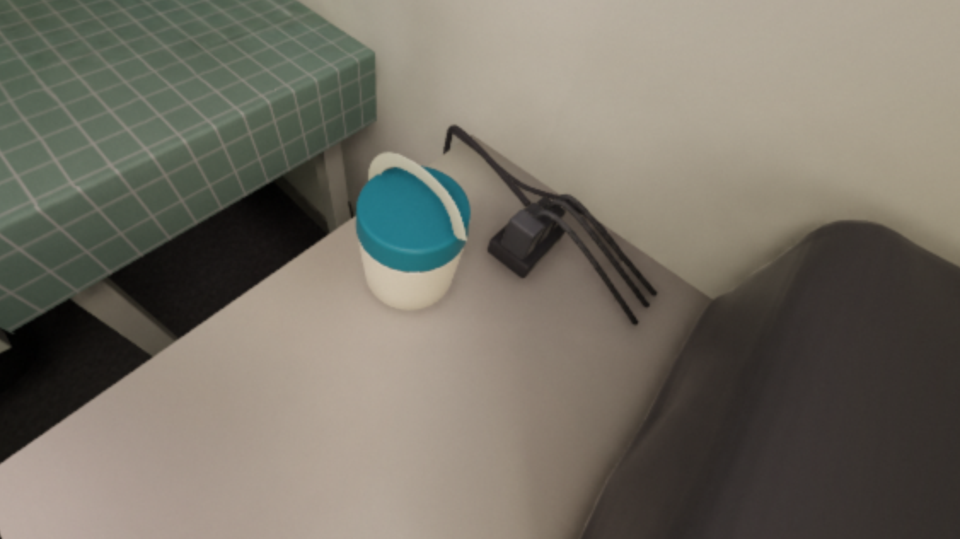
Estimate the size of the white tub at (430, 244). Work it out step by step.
Real span ≈ 14.0 cm
Edges: (382, 300), (431, 169)
Apparent span = √((431 - 382)² + (300 - 169)²) = 140 px
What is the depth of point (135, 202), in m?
0.491
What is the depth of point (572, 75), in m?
0.425
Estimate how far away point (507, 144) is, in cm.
54.8
